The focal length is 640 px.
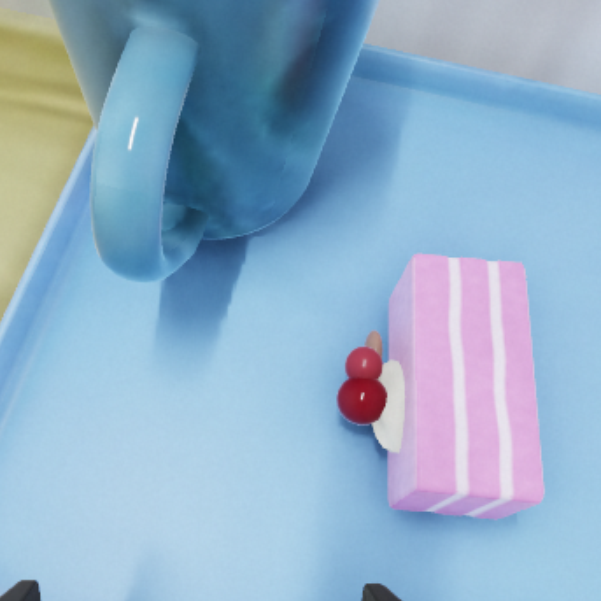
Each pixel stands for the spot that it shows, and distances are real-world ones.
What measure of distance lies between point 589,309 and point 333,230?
0.265ft

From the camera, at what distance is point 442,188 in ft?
0.743

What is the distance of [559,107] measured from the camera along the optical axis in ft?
0.795

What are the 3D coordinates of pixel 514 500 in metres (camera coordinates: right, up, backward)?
(0.049, -0.047, -0.153)

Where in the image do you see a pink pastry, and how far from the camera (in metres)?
(480, 365), 0.167 metres

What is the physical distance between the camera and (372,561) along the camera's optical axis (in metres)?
0.166

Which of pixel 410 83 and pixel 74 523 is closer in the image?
pixel 74 523

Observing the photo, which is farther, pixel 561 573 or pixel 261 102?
pixel 561 573

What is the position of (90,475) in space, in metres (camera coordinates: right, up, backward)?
(-0.057, -0.048, -0.166)

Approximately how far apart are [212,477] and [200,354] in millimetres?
37

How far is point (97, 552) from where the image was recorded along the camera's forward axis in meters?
0.156

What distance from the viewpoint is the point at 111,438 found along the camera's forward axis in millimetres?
171

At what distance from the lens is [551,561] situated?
172 mm

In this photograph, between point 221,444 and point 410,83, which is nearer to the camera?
point 221,444

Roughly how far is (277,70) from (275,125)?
0.018 m

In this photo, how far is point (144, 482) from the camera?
0.547 ft

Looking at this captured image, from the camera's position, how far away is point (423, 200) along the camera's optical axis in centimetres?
22.3

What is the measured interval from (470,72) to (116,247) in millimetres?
159
